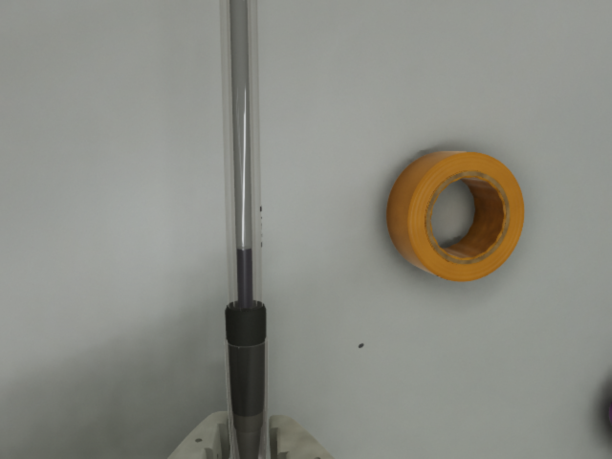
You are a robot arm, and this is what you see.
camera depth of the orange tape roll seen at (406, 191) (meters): 0.186
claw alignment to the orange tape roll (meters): right: 0.038, up: 0.049
